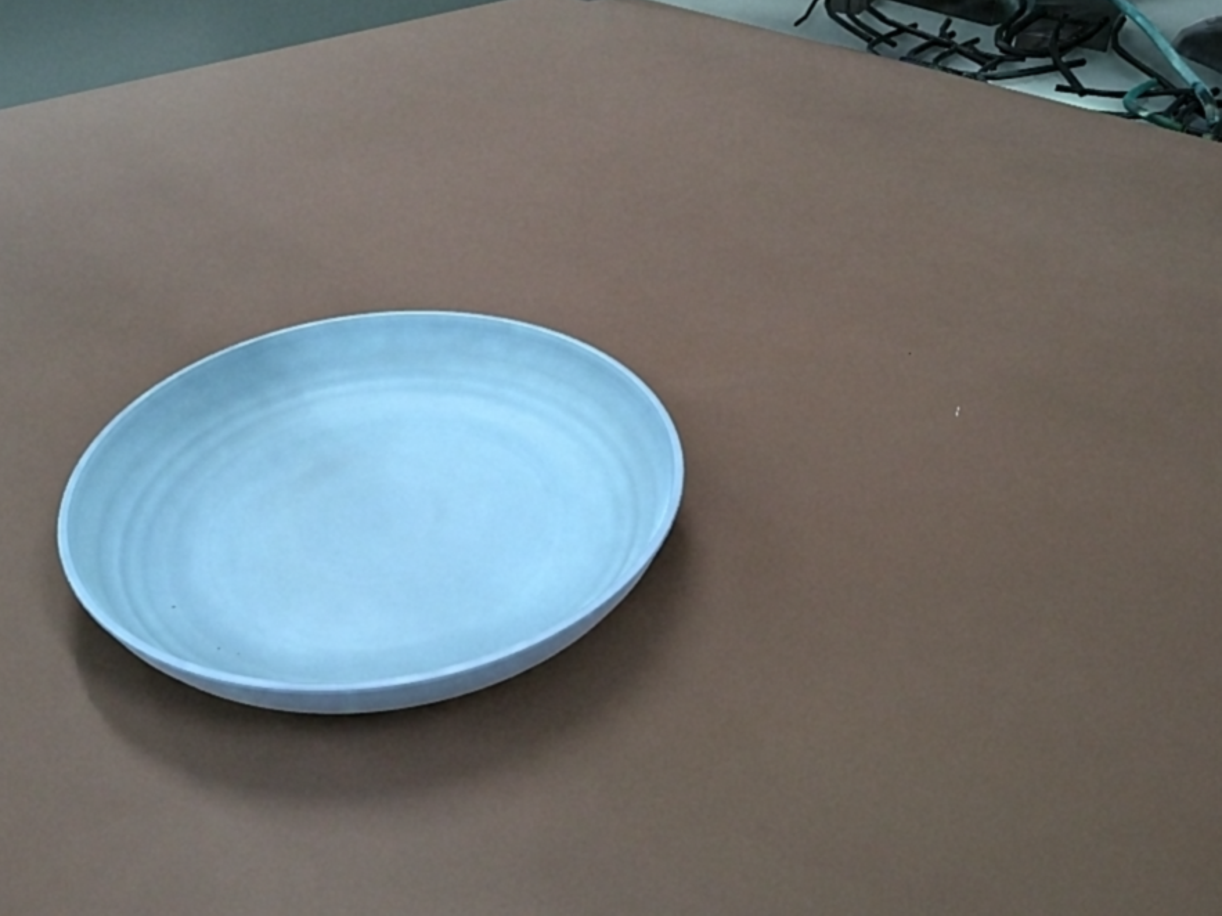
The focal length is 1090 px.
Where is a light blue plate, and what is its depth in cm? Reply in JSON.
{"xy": [388, 552], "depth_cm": 35.4}
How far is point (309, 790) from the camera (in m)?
0.282
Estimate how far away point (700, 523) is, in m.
0.366
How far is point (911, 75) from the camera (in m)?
0.765
